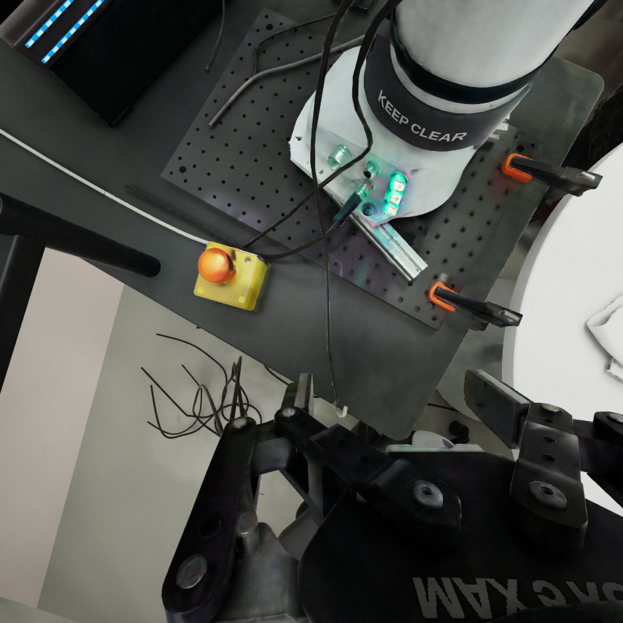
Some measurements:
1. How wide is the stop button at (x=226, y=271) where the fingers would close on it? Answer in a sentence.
I'd estimate 7.0cm.
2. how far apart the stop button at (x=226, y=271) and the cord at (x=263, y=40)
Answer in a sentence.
I get 36.6cm.
